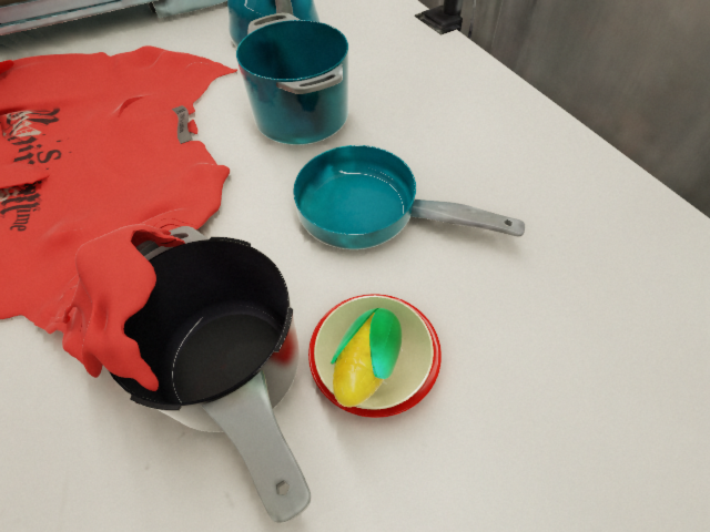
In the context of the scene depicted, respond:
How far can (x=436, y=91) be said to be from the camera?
0.537 metres

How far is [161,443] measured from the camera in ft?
1.016

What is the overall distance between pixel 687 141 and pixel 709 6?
13.7 centimetres

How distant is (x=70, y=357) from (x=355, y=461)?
238mm

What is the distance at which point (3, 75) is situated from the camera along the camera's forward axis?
555 mm

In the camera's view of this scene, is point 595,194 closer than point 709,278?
No

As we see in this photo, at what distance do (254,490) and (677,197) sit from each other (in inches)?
17.97

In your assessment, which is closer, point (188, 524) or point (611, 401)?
point (188, 524)

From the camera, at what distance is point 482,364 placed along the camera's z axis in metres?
0.337

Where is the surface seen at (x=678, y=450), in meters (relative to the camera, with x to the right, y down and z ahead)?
(0.219, 0.125, 0.299)

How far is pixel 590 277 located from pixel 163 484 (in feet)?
1.203

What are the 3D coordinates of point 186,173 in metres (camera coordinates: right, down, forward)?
(-0.169, -0.093, 0.445)

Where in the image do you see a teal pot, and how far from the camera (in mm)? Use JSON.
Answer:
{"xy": [315, 53], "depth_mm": 504}

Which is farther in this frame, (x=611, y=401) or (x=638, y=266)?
(x=638, y=266)

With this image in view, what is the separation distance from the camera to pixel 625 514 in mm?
278

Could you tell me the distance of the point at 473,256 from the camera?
0.395 m

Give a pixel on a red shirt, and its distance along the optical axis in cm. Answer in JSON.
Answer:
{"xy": [80, 235], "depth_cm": 39.6}

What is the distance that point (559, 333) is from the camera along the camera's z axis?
1.149 ft

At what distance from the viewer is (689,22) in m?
0.443

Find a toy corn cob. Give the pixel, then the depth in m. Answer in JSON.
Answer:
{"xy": [369, 336], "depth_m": 0.285}

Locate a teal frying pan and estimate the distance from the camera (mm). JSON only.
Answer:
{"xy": [346, 180], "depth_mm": 451}
